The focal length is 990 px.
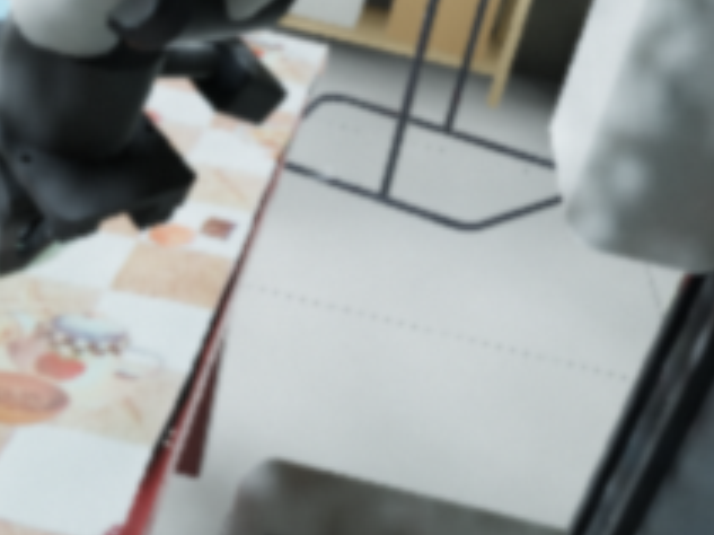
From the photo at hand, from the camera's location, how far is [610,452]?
0.75 meters

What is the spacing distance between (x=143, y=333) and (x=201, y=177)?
205 mm

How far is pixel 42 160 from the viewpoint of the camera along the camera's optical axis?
0.36 meters

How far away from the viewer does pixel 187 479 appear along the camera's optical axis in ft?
4.05

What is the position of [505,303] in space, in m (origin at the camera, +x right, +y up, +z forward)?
(0.263, -0.063, 1.768)

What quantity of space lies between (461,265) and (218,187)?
3.816ft

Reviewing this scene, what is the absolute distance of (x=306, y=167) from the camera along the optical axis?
6.763ft

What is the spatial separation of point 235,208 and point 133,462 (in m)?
0.27

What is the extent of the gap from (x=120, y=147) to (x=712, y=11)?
11.26 inches

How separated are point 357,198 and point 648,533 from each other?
1.36 m

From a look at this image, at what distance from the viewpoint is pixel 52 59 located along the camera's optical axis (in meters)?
0.33

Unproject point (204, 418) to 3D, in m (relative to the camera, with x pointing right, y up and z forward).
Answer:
(-0.183, -0.181, 1.186)

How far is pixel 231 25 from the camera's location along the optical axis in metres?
0.31

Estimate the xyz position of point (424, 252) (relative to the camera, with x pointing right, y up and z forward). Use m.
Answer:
(0.125, 0.029, 1.862)

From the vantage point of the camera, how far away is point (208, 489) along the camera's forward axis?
122.8 cm

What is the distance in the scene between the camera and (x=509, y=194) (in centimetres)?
216.1

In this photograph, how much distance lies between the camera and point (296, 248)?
5.810ft

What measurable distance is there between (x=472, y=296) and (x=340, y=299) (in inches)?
9.97
